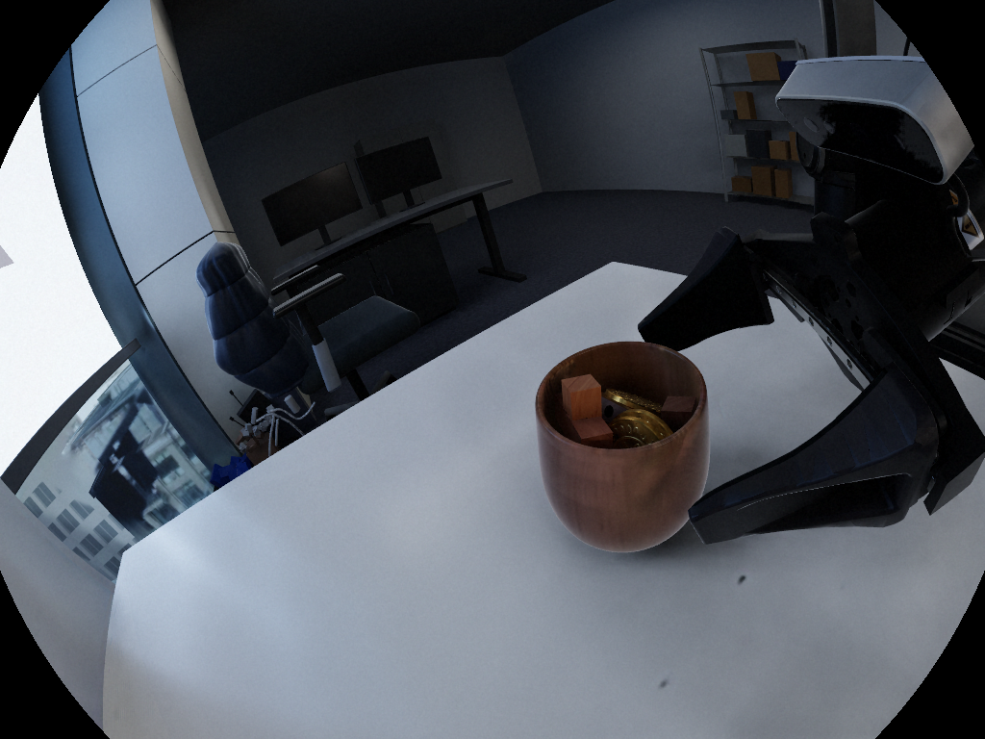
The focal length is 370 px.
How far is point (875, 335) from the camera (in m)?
0.067
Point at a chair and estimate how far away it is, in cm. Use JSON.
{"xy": [375, 321], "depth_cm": 129.1}
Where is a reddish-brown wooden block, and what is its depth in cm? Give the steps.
Pixel: (583, 395)
Edge pixels: (580, 376), (583, 418)
Size in pixels = sqrt((583 - 580)**2 + (418 - 376)**2) = 42 px
Real size ~ 1.6 cm
Distance from the camera = focal length * real size / size in pixels = 370 * 1.6 / 42 = 14.1 cm
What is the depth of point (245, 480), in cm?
27.9
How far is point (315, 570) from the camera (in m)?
0.185
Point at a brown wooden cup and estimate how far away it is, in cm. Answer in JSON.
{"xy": [653, 503], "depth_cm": 11.3}
